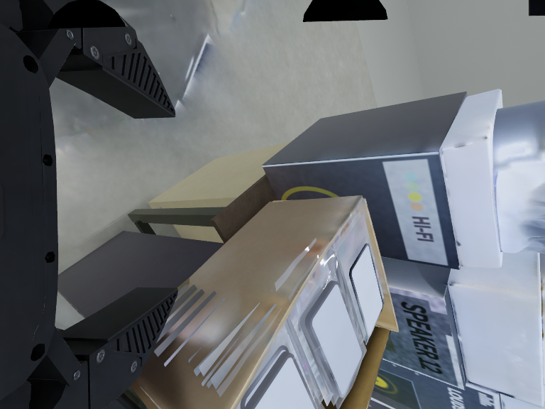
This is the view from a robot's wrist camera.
Can you tell how far the white block at (478, 194) is from the camera?
1: 16.3 inches
2: 30.9 inches
3: 4.5 inches
4: 8.6 inches
1
How far is the white phone case packet at (336, 358) from me, looking through this camera?
1: 7.5 inches
2: 15.0 inches
2
Tell me how far into the scene the point at (472, 316) sits, measured from the camera.
1: 39.5 inches
2: 78.4 inches
3: 155.5 inches
4: 19.9 inches
4
Identify the one closer to the camera: the point at (481, 251) or the point at (285, 311).
1: the point at (285, 311)
2: the point at (481, 251)
1
Give me the range from the camera to the point at (434, 241).
1: 19.7 inches
2: 10.5 inches
3: 37.2 inches
4: 70.1 inches
1
What's the z-distance of the point at (186, 273) from the camera?
1: 82.9 inches
2: 41.6 inches
3: 165.3 inches
4: 20.9 inches
4
How far are the white phone case packet at (336, 358) and the white block at (478, 194) from each other?
1: 26.3 inches
2: 12.5 inches
3: 55.7 inches
2
